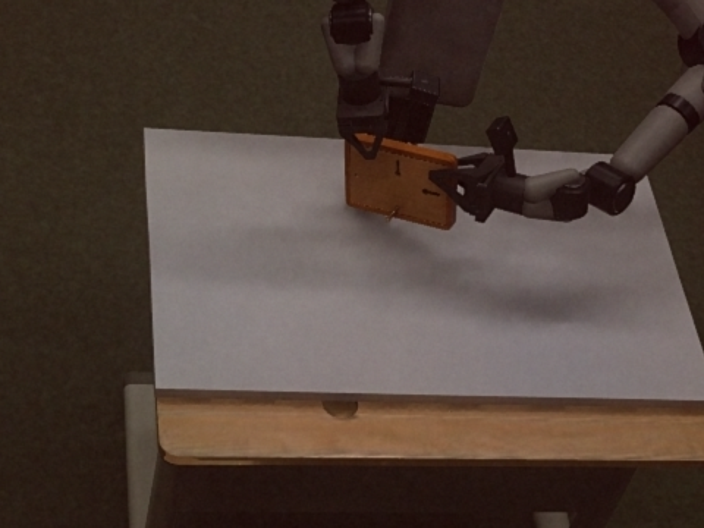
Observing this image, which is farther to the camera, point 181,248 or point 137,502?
point 137,502

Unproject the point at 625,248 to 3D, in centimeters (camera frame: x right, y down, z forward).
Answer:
(42.0, -2.4, 255.4)

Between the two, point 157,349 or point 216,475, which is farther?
point 216,475

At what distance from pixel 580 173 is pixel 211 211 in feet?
1.76

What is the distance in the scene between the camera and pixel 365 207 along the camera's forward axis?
248.2 centimetres

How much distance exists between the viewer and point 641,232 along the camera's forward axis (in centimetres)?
258.5

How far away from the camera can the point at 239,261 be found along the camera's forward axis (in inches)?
94.03

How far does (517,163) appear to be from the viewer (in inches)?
103.86

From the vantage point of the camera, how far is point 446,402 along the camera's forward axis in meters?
2.31

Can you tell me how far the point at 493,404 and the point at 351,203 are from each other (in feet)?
1.27

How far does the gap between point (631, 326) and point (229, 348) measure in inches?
23.71

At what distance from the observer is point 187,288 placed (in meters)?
2.34

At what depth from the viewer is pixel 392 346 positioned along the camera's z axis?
7.657 ft

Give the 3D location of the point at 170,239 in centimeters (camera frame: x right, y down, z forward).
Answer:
(-26.0, -3.5, 239.2)

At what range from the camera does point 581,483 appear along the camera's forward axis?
8.562 feet

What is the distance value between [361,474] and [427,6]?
72.2cm

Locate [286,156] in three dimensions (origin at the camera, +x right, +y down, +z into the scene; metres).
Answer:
(-0.100, -0.165, 2.552)

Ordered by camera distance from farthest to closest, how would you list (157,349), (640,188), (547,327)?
(640,188) > (547,327) > (157,349)

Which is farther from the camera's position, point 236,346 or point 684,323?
point 684,323

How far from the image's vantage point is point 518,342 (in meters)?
2.38

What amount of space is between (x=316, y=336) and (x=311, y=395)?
99 mm

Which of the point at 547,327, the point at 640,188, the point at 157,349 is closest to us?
the point at 157,349

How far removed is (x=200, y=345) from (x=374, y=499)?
1.513ft
